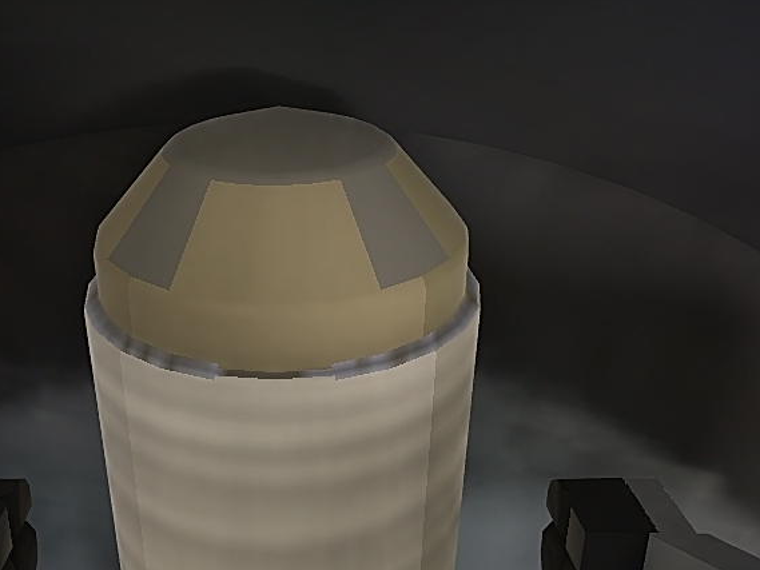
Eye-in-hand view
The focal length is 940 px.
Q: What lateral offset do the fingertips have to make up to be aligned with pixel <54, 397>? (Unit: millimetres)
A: 38 to the left
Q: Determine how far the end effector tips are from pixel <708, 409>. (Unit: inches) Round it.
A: 3
